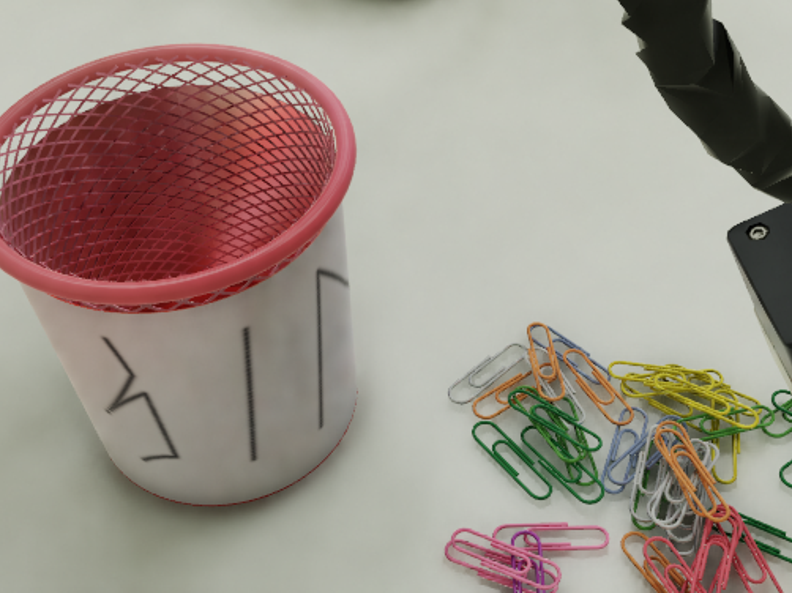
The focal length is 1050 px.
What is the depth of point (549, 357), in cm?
32.0
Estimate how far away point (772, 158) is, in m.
0.134
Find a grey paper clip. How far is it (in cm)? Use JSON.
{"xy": [493, 377], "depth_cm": 31.9}
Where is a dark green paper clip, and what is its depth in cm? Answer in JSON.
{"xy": [499, 459], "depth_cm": 29.8}
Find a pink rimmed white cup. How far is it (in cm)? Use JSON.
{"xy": [226, 267], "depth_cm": 22.4}
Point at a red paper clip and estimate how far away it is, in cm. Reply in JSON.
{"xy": [735, 565], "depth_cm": 27.3}
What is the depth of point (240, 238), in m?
0.327
